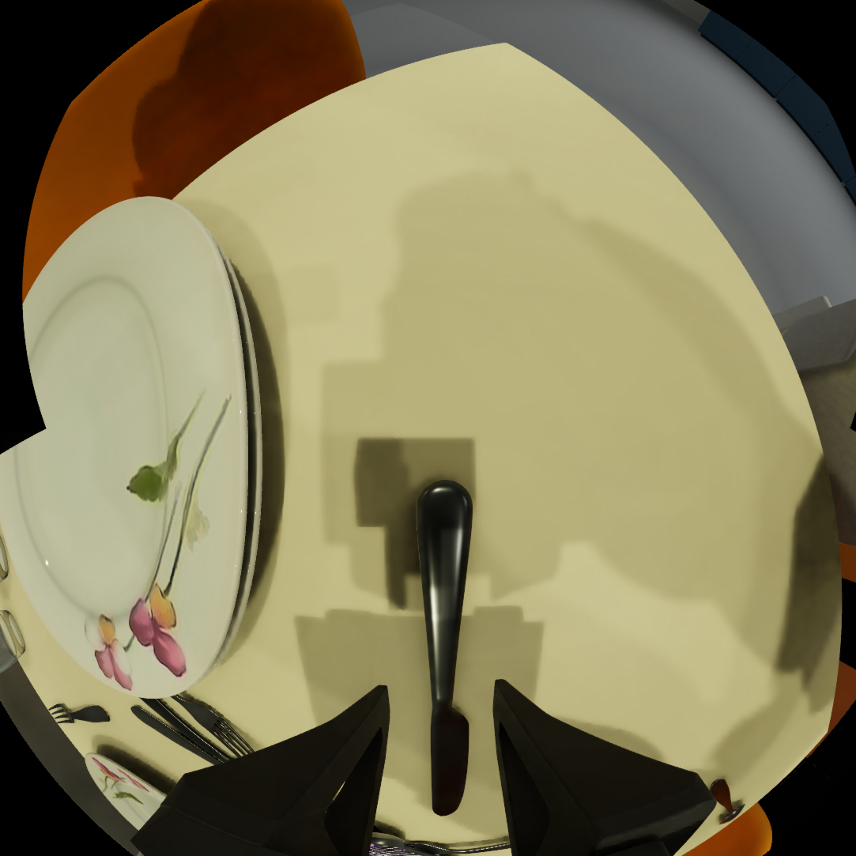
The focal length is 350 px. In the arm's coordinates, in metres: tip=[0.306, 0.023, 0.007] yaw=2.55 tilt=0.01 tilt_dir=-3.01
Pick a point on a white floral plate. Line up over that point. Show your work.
White floral plate: at (126, 503)
Where the gripper would land: (441, 642)
Offset right in the image ≈ -0.146 m
Offset up in the image ≈ 0.055 m
Image right, in the arm's axes = (cos(yaw), sin(yaw)) = (cos(2.55), sin(2.55)) = (-0.830, 0.558)
Image up, in the arm's axes = (-sin(yaw), cos(yaw)) = (-0.558, -0.830)
Move = offset right × image right + offset up × image up = -0.146 × (-0.830, 0.558) + 0.055 × (-0.558, -0.830) = (0.090, -0.127) m
Target = tip + move = (0.306, 0.023) + (0.090, -0.127) = (0.396, -0.104) m
Length of the move = √(0.090² + (-0.127)²) = 0.156 m
Lined up already (within 0.02 m)? 0.156 ≥ 0.02, so no
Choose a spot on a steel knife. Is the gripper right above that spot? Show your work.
Steel knife: at (442, 564)
Where the gripper would land: (441, 642)
Offset right in the image ≈ 0.000 m
Offset up in the image ≈ 0.035 m
Image right, in the arm's axes = (cos(yaw), sin(yaw)) = (cos(2.55), sin(2.55)) = (-0.830, 0.558)
Image up, in the arm's axes = (-sin(yaw), cos(yaw)) = (-0.558, -0.830)
Move = offset right × image right + offset up × image up = 0.000 × (-0.830, 0.558) + 0.035 × (-0.558, -0.830) = (-0.020, -0.029) m
Target = tip + move = (0.306, 0.023) + (-0.020, -0.029) = (0.286, -0.006) m
Length of the move = √((-0.020)² + (-0.029)²) = 0.035 m
Lined up (within 0.02 m)? 0.035 ≥ 0.02, so no
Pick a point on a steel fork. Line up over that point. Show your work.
Steel fork: at (207, 715)
Where the gripper would land: (441, 642)
Offset right in the image ≈ -0.141 m
Offset up in the image ≈ -0.078 m
Image right, in the arm's axes = (cos(yaw), sin(yaw)) = (cos(2.55), sin(2.55)) = (-0.830, 0.558)
Image up, in the arm's axes = (-sin(yaw), cos(yaw)) = (-0.558, -0.830)
Move = offset right × image right + offset up × image up = -0.141 × (-0.830, 0.558) + (-0.078) × (-0.558, -0.830) = (0.161, -0.014) m
Target = tip + move = (0.306, 0.023) + (0.161, -0.014) = (0.467, 0.009) m
Length of the move = √(0.161² + (-0.014)²) = 0.162 m
Lined up already (within 0.02 m)? 0.162 ≥ 0.02, so no
